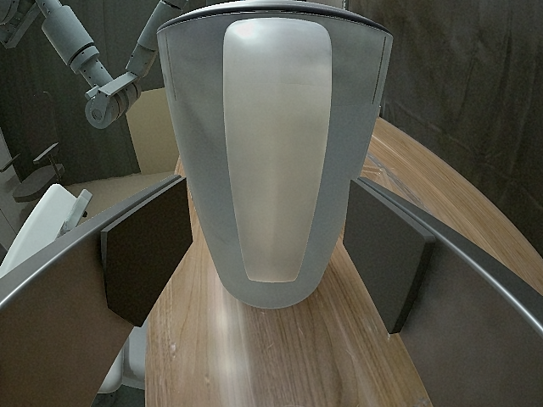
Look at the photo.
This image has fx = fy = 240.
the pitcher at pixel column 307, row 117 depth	6.1 cm
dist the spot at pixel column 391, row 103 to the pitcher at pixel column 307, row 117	90.2 cm
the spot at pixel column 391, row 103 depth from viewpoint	76.0 cm
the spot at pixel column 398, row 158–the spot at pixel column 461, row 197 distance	20.1 cm
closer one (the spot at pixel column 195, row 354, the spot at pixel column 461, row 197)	The spot at pixel column 195, row 354
